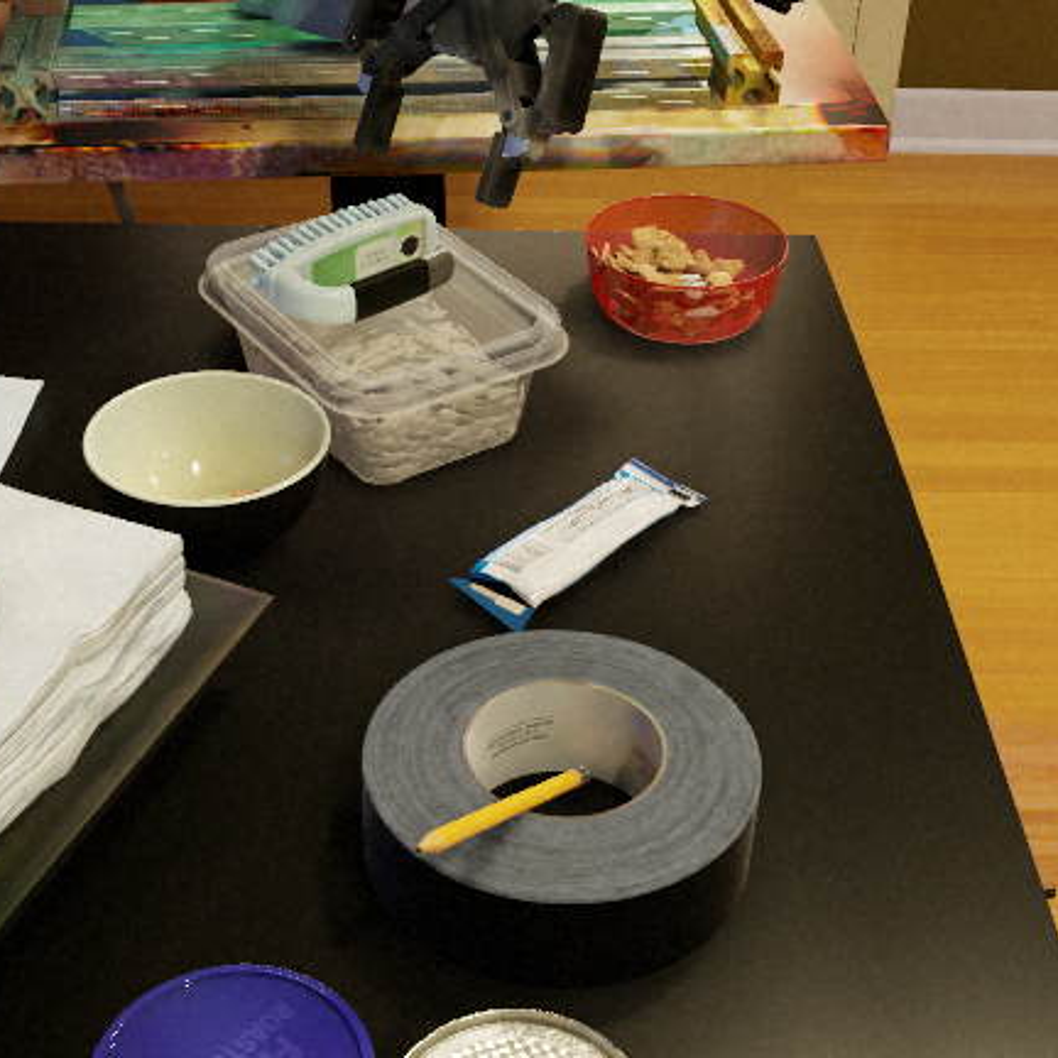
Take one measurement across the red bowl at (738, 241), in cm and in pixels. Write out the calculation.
Real span ≈ 10.9 cm
Edge pixels: (590, 268), (781, 268)
Span in pixels = 781 − 590 = 191 px
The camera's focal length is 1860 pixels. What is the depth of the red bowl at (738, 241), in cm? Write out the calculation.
Distance from the camera = focal length × real span / span in pixels = 1860 × 10.9 / 191 = 106.1 cm
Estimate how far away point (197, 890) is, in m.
0.725
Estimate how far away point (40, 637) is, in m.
0.712
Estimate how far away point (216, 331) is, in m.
1.076
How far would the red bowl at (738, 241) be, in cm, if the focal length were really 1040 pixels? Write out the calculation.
Distance from the camera = focal length × real span / span in pixels = 1040 × 10.9 / 191 = 59.4 cm
